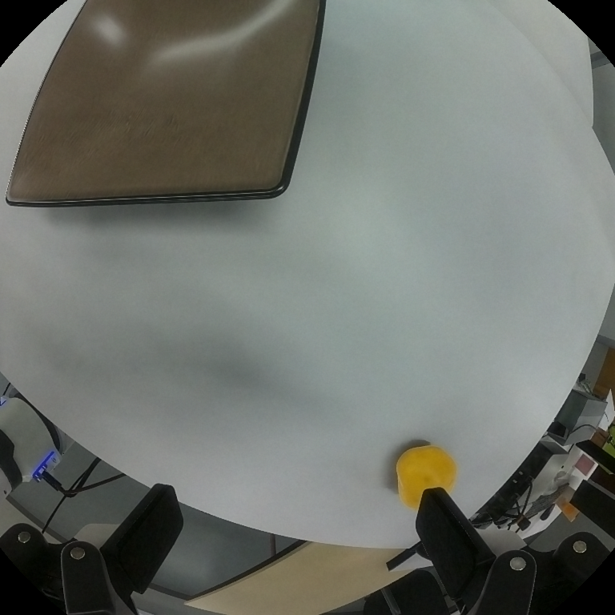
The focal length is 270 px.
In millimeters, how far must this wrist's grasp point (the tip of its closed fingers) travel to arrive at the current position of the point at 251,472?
177

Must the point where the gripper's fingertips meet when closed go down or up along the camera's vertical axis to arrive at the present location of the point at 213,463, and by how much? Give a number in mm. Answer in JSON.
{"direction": "down", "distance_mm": 80}

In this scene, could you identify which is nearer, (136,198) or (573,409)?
(136,198)

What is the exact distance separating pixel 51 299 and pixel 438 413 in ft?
1.296

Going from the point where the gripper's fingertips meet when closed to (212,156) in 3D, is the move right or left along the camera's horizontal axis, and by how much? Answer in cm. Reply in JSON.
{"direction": "left", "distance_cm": 4.8}

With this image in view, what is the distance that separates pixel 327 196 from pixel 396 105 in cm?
10.7

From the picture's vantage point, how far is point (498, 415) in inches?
10.19

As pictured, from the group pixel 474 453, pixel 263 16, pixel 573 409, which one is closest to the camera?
pixel 263 16

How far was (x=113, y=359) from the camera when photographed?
0.616 ft

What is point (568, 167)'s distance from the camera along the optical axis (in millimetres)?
202

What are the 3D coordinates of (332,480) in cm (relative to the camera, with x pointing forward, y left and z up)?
(24.2, -2.7, -18.2)

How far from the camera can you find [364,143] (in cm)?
17.7

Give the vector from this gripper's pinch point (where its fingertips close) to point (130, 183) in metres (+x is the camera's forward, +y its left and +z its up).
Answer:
(0.032, 0.096, 0.141)

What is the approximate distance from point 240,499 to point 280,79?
1.206 ft

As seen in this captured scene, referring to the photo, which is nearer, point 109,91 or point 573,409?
point 109,91

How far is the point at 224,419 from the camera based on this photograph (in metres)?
0.211

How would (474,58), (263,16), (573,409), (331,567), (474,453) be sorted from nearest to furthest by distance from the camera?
(263,16), (474,58), (474,453), (573,409), (331,567)

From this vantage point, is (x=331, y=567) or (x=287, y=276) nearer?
(x=287, y=276)

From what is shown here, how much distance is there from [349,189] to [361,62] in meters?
0.125

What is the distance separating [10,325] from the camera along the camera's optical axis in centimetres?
16.3

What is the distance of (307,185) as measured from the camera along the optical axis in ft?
0.590

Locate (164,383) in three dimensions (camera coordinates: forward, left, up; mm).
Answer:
(198, 120, -64)

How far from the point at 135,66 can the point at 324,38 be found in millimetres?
159

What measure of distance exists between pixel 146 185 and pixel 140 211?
0.205 feet

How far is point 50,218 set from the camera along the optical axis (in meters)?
0.152

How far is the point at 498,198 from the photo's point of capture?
0.199m

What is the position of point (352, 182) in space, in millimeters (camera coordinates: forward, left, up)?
(183, -34, 92)
